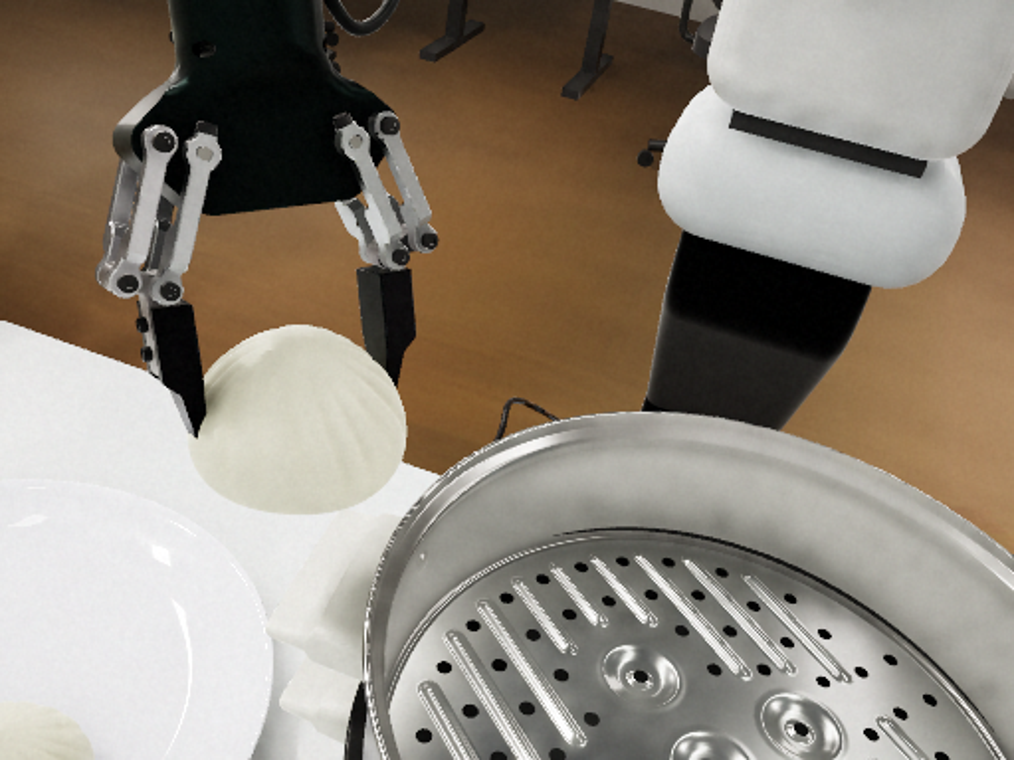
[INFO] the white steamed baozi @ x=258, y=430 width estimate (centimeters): 7.0
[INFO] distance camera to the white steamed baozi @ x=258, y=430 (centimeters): 32.8
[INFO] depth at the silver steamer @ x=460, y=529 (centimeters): 44.5
